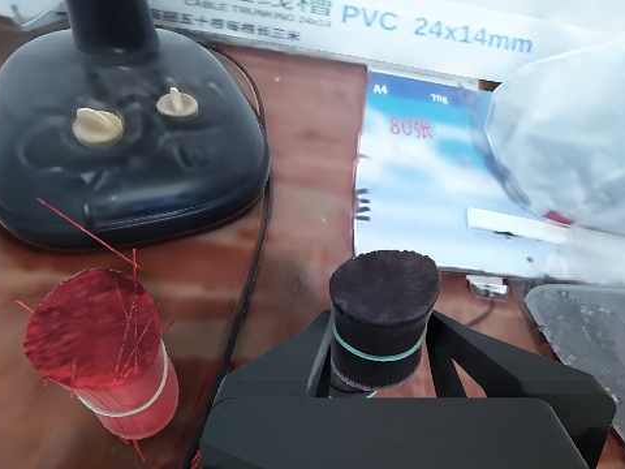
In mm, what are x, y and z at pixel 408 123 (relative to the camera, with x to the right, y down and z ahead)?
(108, -125, 436)

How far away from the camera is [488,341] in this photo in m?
0.11

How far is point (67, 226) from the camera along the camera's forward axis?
27.6 centimetres

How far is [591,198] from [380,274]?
0.963ft

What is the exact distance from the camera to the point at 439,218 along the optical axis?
0.35 m

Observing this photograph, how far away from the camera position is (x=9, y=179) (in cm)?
27.4

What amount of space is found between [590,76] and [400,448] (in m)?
0.45

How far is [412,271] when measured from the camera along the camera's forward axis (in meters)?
0.14

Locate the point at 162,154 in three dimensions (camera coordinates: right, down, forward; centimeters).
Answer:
(-10.7, -5.7, 29.2)

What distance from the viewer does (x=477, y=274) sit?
0.32 m

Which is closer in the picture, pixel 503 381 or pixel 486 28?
pixel 503 381

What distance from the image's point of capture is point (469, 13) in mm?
470

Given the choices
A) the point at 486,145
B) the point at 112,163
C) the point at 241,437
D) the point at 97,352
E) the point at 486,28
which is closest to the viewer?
the point at 241,437

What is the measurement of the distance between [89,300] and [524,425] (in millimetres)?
169

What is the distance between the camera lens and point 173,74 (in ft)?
1.12

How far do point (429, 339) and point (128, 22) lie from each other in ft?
1.12

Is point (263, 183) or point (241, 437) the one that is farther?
point (263, 183)

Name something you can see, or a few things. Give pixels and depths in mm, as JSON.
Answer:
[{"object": "black power cord", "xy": [250, 275], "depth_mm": 291}, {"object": "small white scrap", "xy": [503, 296], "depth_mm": 303}, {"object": "black desk fan", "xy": [121, 106], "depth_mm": 305}, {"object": "white flat strip", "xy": [491, 220], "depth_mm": 344}]
